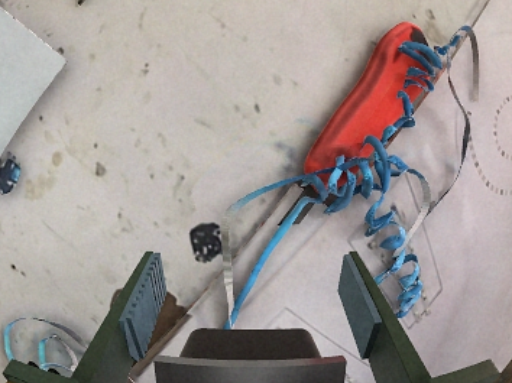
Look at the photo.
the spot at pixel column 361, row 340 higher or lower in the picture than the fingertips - lower
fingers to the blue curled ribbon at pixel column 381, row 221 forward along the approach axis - 2.9 inches
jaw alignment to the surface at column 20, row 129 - left 7.5 inches / up 2.2 inches
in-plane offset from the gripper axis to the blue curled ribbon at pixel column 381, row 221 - right 3.8 inches / down 0.5 inches
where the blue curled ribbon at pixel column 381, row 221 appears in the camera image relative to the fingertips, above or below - above
